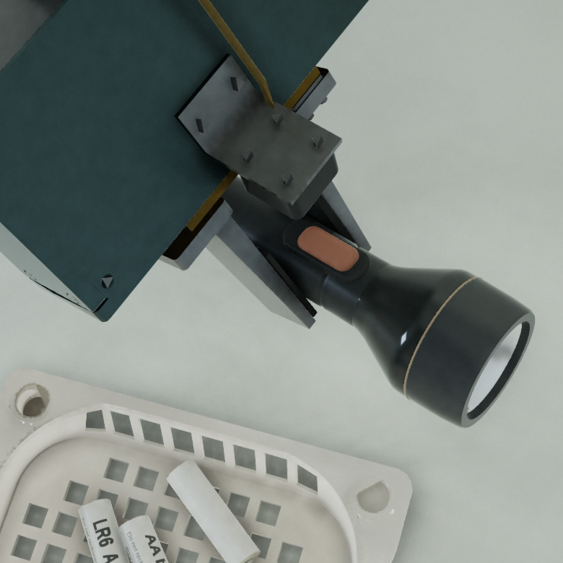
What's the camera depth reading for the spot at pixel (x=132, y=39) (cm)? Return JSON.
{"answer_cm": 35.8}
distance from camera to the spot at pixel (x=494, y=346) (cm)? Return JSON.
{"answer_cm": 40.2}
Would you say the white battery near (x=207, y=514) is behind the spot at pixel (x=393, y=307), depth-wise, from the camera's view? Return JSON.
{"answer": true}
